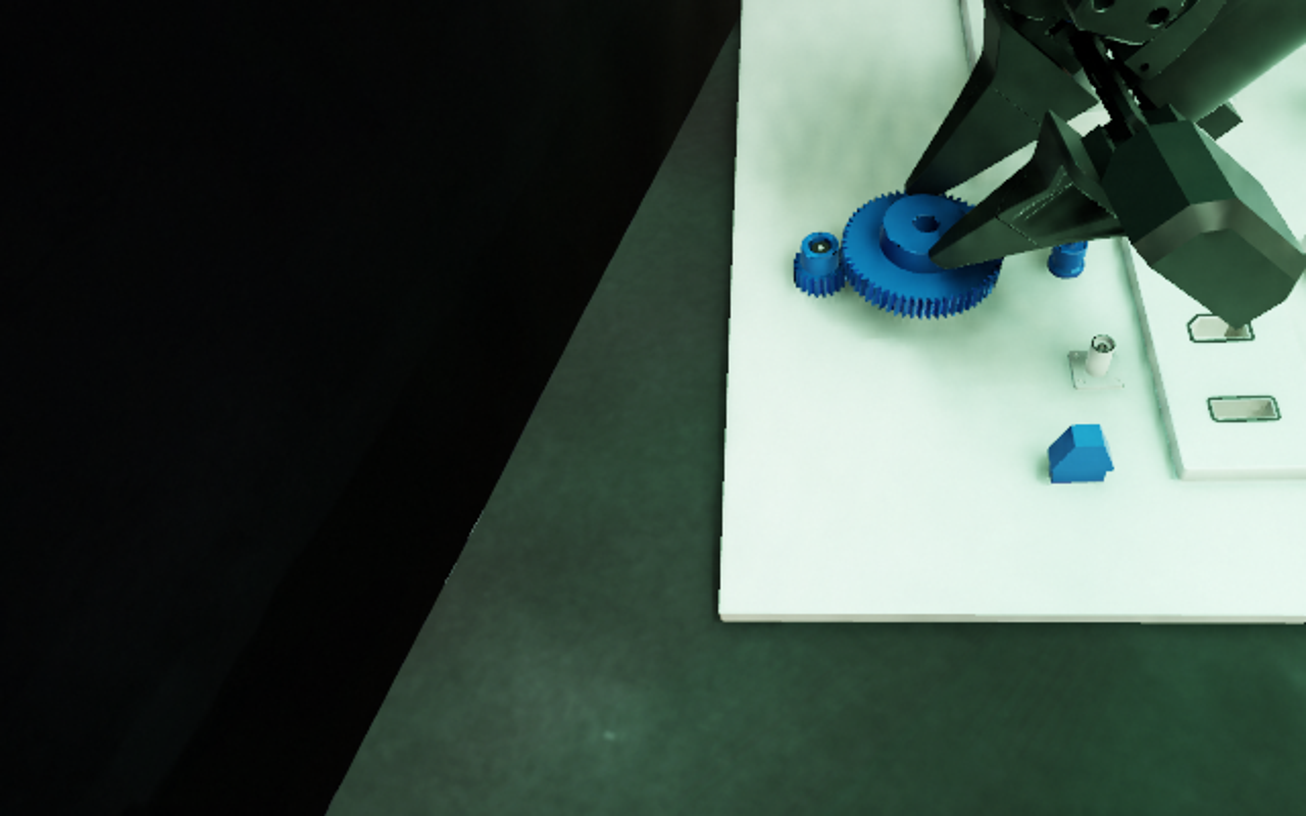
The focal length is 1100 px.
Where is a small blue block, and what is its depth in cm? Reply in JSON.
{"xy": [1072, 451], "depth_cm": 37.3}
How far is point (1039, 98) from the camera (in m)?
0.406
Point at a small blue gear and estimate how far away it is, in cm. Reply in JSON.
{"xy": [827, 272], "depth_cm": 45.1}
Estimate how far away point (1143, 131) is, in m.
0.318
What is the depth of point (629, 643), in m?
0.388
